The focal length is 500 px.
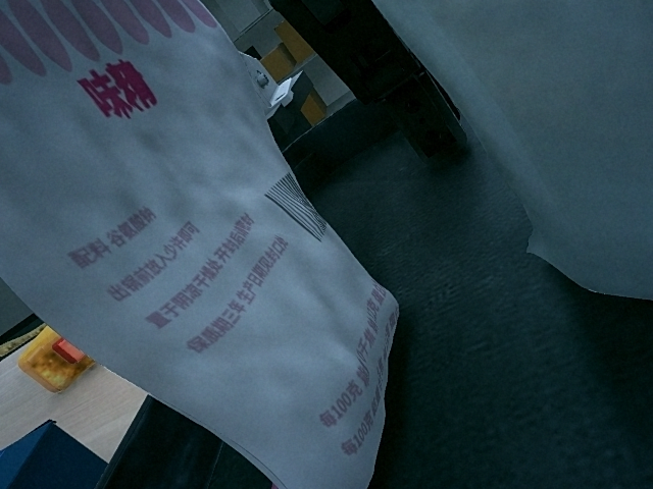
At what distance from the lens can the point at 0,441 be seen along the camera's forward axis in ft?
1.138

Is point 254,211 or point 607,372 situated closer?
point 607,372

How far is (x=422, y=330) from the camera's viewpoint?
0.152m

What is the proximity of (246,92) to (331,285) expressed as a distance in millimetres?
69

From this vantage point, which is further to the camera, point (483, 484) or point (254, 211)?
point (254, 211)

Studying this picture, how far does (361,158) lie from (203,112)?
0.181 m

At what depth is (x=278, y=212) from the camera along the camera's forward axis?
0.134 metres

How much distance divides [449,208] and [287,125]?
414mm

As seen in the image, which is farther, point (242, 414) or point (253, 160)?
point (253, 160)

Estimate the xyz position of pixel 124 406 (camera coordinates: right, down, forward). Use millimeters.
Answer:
(-105, 85, 259)

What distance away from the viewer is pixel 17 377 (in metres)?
0.467

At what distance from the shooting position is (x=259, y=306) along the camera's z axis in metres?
0.109

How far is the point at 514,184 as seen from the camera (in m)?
0.108

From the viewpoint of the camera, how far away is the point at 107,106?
4.37 inches

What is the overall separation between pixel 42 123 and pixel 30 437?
151 mm

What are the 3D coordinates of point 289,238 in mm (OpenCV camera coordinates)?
(-10, -1, 130)

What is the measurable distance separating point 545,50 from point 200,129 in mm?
92

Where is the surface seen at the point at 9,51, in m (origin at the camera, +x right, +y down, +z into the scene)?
(-0.060, -0.036, 0.094)

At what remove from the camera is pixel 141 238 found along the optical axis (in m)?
0.100

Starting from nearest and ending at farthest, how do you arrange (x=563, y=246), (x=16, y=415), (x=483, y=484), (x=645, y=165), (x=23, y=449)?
(x=645, y=165) < (x=483, y=484) < (x=563, y=246) < (x=23, y=449) < (x=16, y=415)

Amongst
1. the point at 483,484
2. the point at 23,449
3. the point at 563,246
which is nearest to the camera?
the point at 483,484

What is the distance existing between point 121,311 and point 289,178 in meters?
0.073

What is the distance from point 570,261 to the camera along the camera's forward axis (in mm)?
124
